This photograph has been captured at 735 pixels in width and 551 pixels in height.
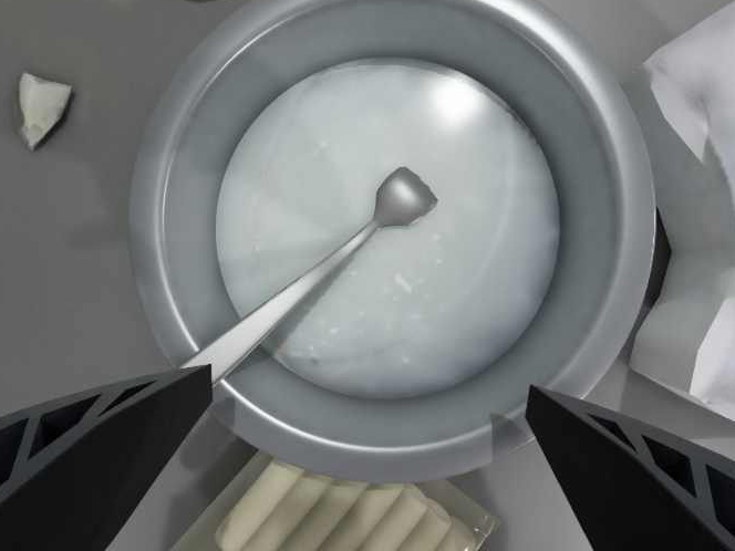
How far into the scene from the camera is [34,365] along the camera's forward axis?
0.724 ft

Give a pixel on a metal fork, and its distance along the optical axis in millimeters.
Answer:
(231, 344), 154 millimeters

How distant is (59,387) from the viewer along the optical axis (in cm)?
22.0

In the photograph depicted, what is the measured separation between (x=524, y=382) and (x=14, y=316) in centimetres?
25.4

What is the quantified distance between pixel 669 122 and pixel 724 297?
0.070 meters

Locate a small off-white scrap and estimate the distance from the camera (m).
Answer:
(31, 102), 0.220 m

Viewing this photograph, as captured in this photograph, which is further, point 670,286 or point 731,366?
point 670,286

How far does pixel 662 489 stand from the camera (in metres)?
0.068

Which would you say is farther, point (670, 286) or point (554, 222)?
point (670, 286)

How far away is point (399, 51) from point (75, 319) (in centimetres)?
20.9

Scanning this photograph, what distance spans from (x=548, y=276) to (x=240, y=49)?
14.8cm

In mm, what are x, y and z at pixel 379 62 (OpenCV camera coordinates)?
(5, -91, 177)

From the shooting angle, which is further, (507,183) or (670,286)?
(670,286)

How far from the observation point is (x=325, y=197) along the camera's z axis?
0.584ft

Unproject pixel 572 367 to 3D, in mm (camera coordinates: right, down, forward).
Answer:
(70, 31, 142)

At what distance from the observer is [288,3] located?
0.152 metres

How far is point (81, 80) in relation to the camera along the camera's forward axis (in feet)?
0.734

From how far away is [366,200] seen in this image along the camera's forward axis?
0.579 feet

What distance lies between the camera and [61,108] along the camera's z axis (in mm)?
220
